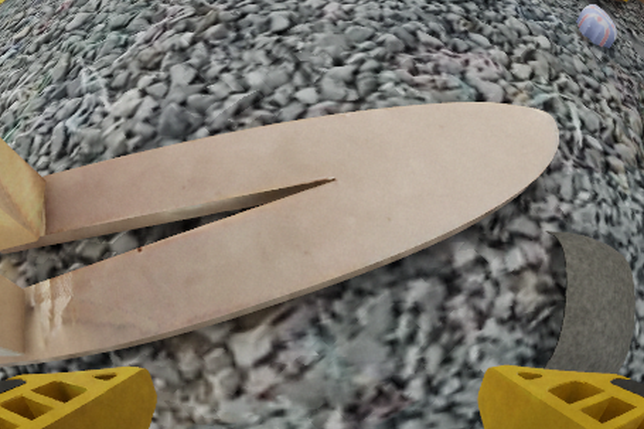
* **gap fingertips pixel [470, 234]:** 150 mm.
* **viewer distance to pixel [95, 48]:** 298 mm.
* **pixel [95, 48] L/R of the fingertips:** Left.
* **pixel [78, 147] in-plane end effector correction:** Left by 188 mm, up by 47 mm.
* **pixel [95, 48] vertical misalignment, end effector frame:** Up by 141 mm.
